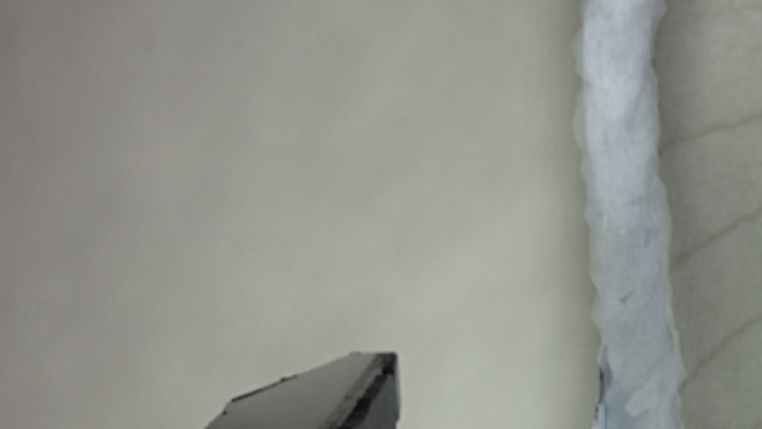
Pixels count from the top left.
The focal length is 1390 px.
**What's the fingertip-to-target distance if the target is point 4,249?
[a] 29.5 centimetres [b] 8.0 centimetres [c] 12.3 centimetres [d] 19.1 centimetres**
[b] 8.0 centimetres

